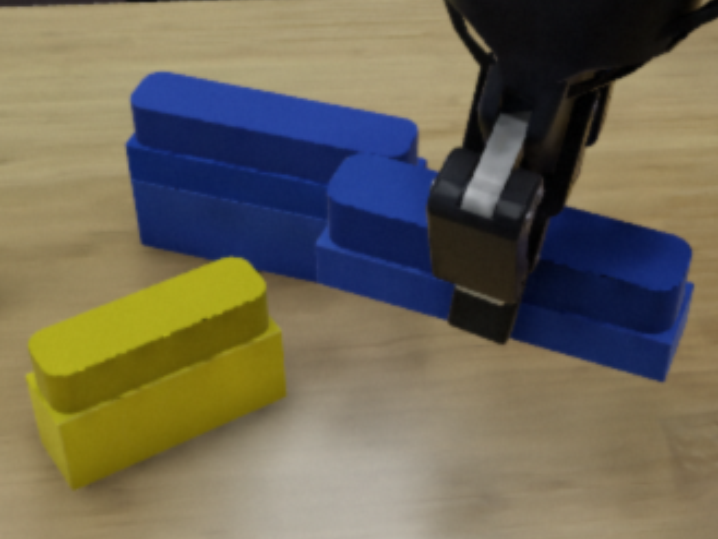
[request] How far are the yellow block located at [156, 343] and the surface at [356, 267] from each other? Roughly is fine. Reply in plain English.
[reply] Best guess: 10 centimeters.
[request] What's the z-distance of the long blue block located at [596, 289] from the camera? Roughly is fine. Reply in plain English.
[reply] 49 centimeters or so.
[request] How far off is the surface at [612, 273] from whoever took this picture? Roughly is fine. Reply in plain English.
[reply] Somewhere near 49 centimeters.
[request] Please report the distance between the lens and the yellow block located at [156, 343]. Roughly is fine. Reply in plain English.
[reply] 58 centimeters, roughly.
[request] I'd like the distance from the camera to the surface at [256, 73]. Roughly is fine. Reply in plain English.
[reply] I'd estimate 81 centimeters.
[request] Find the distance between the surface at [241, 158] and the camera. Roughly is fine. Reply in plain English.
[reply] Somewhere near 66 centimeters.
